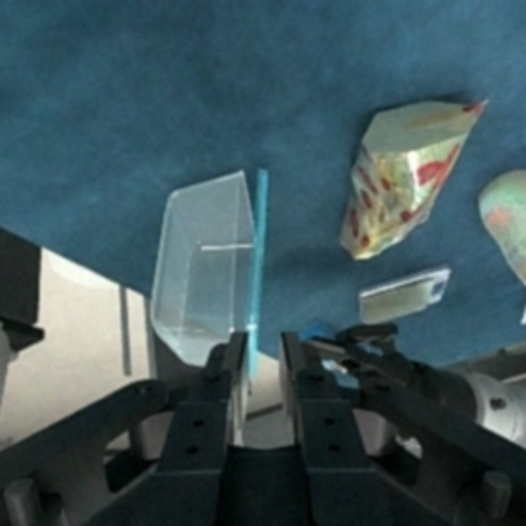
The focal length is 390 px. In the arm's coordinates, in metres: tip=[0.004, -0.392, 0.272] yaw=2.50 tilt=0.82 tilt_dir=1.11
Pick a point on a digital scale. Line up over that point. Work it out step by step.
Digital scale: at (394, 304)
Going straight down, the gripper lands at: (204, 77)
Offset right in the picture ~ 0.219 m
Offset up in the picture ~ -0.340 m
Picture right, in the arm's axes = (cos(yaw), sin(yaw)) = (cos(2.50), sin(2.50)) = (-0.801, 0.598)
Picture up, in the arm's axes = (-sin(yaw), cos(yaw)) = (-0.598, -0.801)
Move = offset right * picture right + offset up * picture up = 0.219 * (-0.801, 0.598) + (-0.340) * (-0.598, -0.801) = (0.028, 0.403) m
Goal = tip + move = (0.004, -0.392) + (0.028, 0.403) = (0.032, 0.011) m
Distance to move = sqrt(0.028**2 + 0.403**2) = 0.404 m
Lined up before the move (within 0.02 m)? 0.404 >= 0.02, so no
